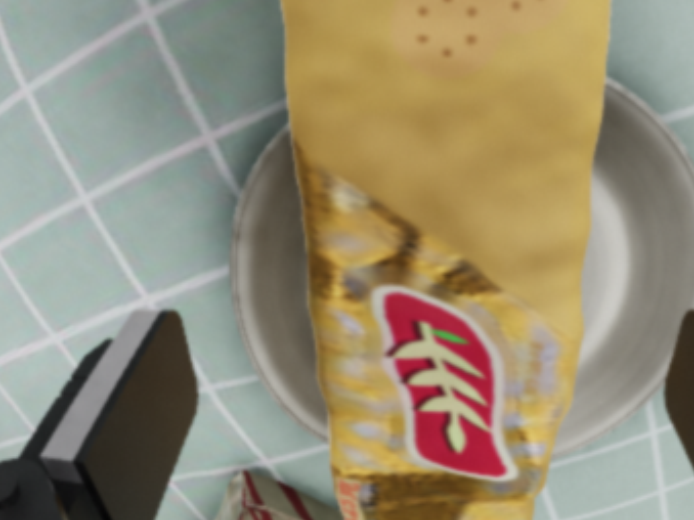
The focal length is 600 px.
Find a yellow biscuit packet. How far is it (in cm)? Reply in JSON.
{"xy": [443, 170], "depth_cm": 10.4}
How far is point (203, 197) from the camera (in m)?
0.165
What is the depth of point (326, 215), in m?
0.108
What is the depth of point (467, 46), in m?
0.092
